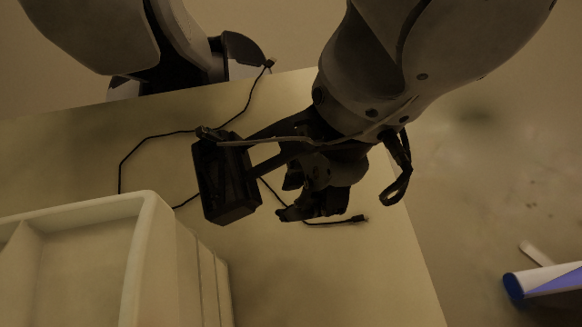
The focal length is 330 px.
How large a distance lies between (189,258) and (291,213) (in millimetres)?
102

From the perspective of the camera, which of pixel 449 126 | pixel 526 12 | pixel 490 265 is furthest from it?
pixel 449 126

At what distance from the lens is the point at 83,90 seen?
65.49 inches

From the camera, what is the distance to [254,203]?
235mm

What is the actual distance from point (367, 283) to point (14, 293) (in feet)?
1.168

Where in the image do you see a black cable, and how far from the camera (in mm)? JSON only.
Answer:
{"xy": [270, 64], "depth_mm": 627}

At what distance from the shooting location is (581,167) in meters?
1.303

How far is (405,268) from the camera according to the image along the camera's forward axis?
0.430 metres

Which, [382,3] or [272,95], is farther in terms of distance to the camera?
[272,95]

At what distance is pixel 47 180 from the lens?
52.7 cm

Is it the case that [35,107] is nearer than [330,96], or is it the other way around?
[330,96]

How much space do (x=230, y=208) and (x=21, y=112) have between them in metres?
1.913

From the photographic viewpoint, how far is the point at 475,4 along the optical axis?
0.435 feet

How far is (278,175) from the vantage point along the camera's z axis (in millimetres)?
508

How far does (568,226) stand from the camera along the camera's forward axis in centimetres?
119.1

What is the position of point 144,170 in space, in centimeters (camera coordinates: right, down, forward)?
(-23.5, 1.1, 52.6)

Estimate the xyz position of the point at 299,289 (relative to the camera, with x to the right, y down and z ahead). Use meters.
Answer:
(0.011, 0.163, 0.424)

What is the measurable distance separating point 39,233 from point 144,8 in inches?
18.81
